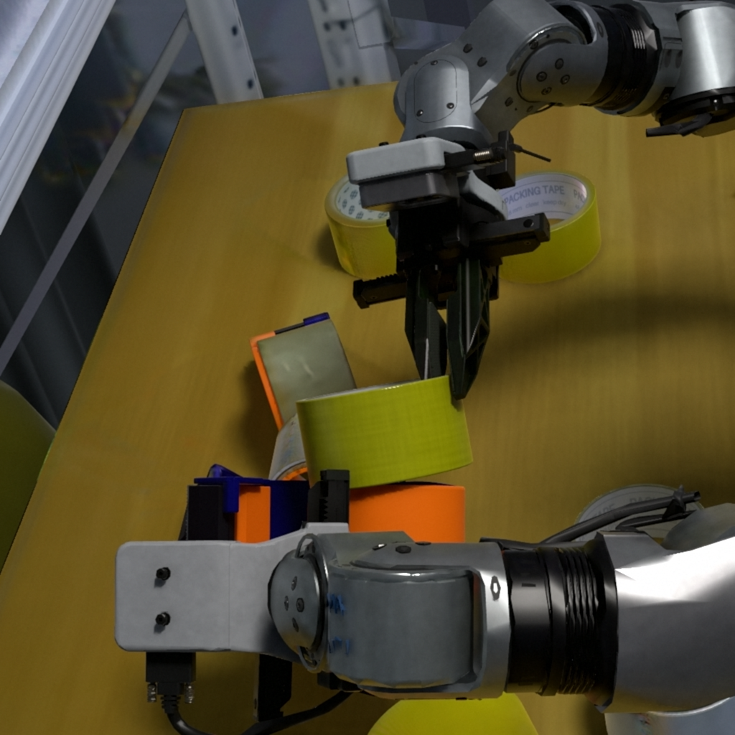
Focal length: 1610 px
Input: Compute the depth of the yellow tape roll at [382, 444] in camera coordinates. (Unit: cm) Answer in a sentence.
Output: The yellow tape roll at [382, 444] has a depth from the camera of 79.1 centimeters.
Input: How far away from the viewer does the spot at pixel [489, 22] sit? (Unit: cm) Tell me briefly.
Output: The depth of the spot at pixel [489, 22] is 88.0 centimeters.
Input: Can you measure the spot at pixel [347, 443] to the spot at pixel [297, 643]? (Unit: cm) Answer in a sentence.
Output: The distance of the spot at pixel [347, 443] from the spot at pixel [297, 643] is about 14.6 centimeters.
